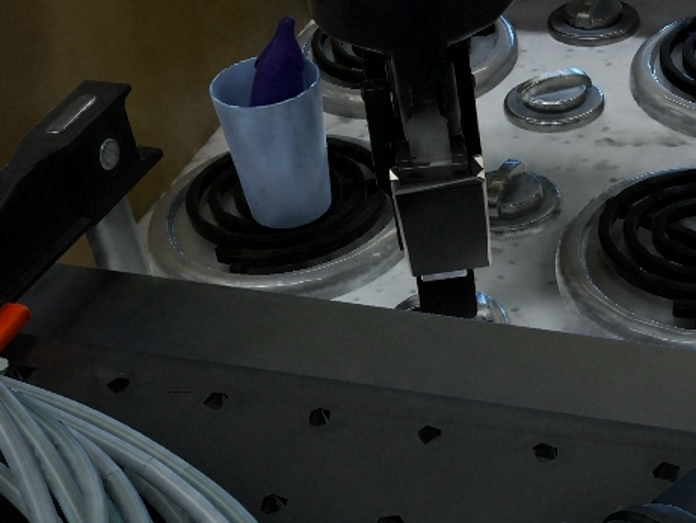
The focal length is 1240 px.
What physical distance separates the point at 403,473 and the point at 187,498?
4.7cm

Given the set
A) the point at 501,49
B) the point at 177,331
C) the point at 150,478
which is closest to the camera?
the point at 150,478

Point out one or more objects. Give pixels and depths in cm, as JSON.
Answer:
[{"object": "blue cup", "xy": [290, 159], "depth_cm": 54.3}, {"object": "hob knob", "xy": [572, 92], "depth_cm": 64.2}]

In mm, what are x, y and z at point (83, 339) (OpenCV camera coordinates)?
(-68, 20, 324)

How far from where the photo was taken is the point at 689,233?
52.9cm

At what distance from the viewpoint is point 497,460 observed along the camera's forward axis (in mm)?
253

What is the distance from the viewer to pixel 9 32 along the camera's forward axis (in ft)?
1.71

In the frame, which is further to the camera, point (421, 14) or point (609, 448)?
point (421, 14)

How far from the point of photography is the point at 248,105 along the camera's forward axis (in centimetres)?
57.1

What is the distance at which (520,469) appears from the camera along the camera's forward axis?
0.25 meters

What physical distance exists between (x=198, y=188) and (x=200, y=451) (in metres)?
0.35

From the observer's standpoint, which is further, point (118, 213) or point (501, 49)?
point (501, 49)

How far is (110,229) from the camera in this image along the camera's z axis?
0.35 m

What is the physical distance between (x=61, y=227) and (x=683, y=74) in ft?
1.31

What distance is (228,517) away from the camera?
233 millimetres

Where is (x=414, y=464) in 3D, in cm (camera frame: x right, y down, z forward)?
(1.4, 4.2, 25.6)

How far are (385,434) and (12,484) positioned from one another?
0.257 feet

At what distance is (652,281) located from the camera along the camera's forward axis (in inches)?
19.68
